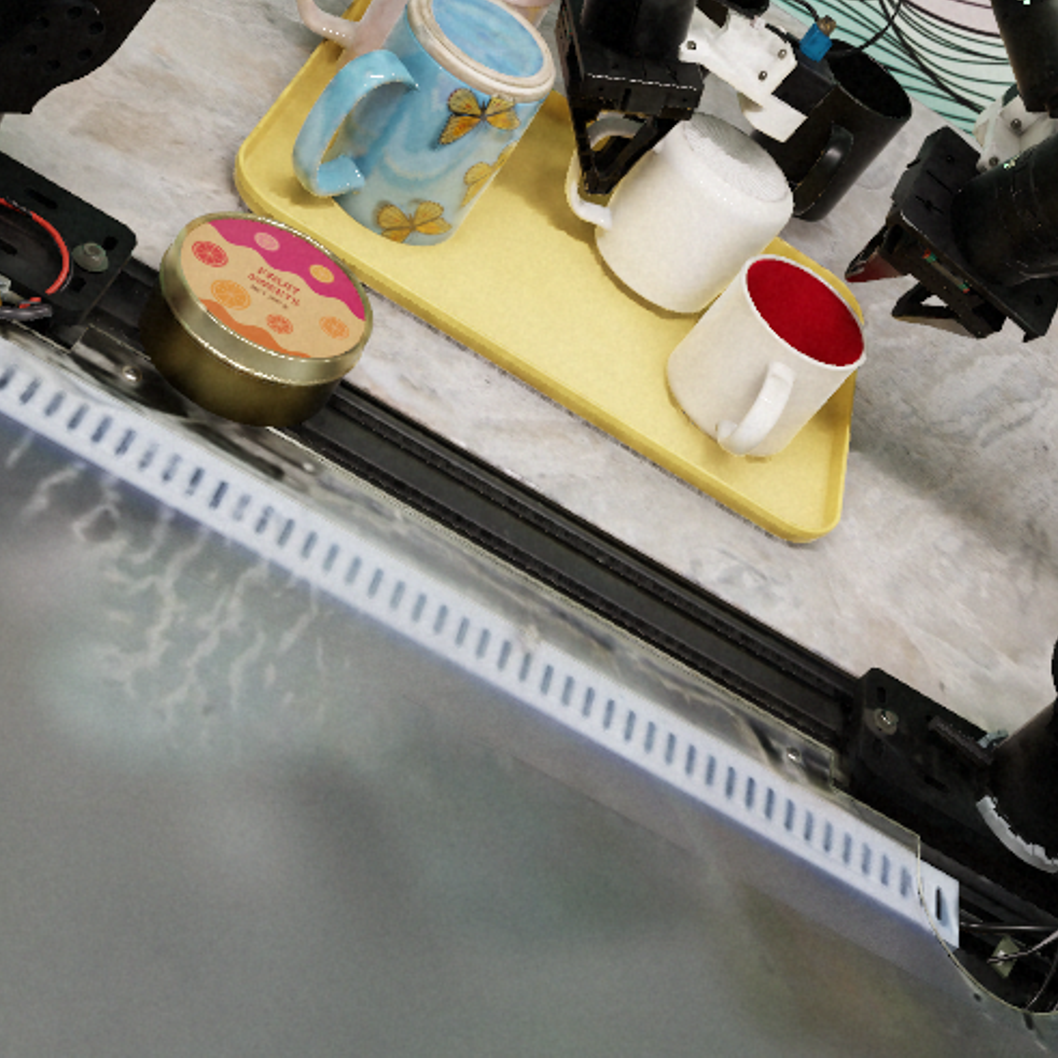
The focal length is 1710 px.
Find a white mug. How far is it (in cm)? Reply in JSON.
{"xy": [761, 365], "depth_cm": 90.6}
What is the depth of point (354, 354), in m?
0.764
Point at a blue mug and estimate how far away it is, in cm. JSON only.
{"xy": [378, 149], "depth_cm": 87.6}
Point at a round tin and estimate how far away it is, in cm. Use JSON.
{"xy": [240, 397], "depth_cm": 74.8}
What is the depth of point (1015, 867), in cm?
83.2
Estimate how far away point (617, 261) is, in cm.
98.4
